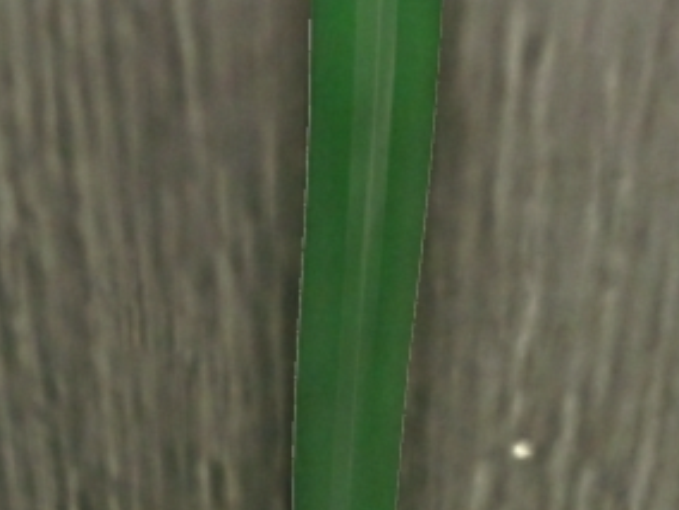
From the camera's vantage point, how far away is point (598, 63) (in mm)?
126

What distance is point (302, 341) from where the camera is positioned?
0.464 ft

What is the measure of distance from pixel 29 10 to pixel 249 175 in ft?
0.08

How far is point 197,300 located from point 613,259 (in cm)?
3.9

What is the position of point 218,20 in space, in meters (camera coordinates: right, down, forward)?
(-0.010, -0.020, 0.127)

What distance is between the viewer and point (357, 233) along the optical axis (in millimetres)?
133

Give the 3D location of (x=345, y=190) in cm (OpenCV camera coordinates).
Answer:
(0.0, -0.5, 13.0)

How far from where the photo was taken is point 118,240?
143 millimetres

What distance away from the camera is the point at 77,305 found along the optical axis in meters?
0.15

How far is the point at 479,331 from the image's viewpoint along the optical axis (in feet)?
0.47

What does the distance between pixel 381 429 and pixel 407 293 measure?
1.6 cm

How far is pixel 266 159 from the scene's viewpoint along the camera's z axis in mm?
135

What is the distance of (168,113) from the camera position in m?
0.13

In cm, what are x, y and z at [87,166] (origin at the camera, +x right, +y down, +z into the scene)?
(-2.3, -0.8, 13.8)

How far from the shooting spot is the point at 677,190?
0.13 meters
